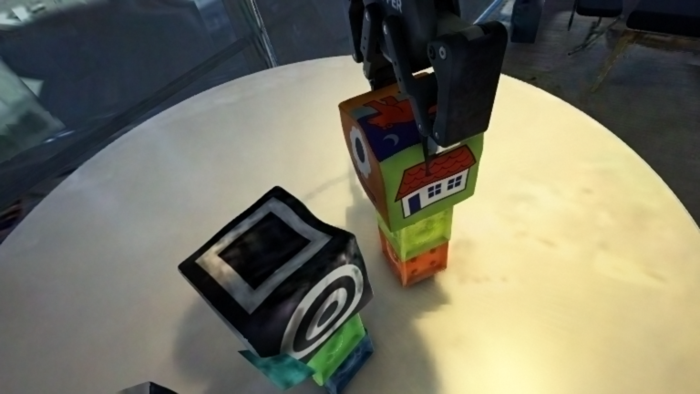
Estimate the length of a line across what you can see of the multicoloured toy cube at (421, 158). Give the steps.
Real size ≈ 10.5 cm
Edges: (390, 84), (444, 210)
Apparent size = √((444 - 390)² + (210 - 84)²) = 137 px
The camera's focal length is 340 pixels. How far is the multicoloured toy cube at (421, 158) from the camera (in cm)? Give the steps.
Depth = focal length · real size / apparent size = 340 · 10.5 / 137 = 26.1 cm
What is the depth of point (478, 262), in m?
0.377
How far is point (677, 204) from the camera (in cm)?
38.5
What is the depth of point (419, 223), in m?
0.304
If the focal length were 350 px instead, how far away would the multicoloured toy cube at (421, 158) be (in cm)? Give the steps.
Depth = focal length · real size / apparent size = 350 · 10.5 / 137 = 26.8 cm
